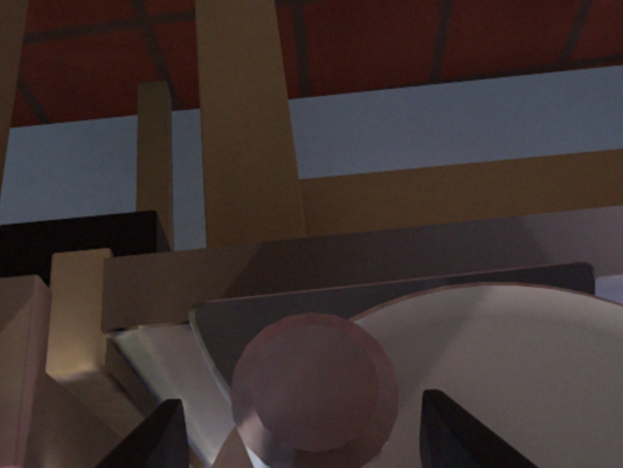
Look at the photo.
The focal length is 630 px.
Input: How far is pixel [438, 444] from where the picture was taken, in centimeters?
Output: 10.0cm
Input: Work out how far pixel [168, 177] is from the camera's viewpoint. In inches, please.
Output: 39.4in
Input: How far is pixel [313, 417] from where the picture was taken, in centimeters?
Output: 8.0cm
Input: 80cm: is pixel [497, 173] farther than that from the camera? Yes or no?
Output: no
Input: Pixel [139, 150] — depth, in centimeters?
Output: 101.4cm
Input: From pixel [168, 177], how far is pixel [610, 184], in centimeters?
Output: 76.6cm
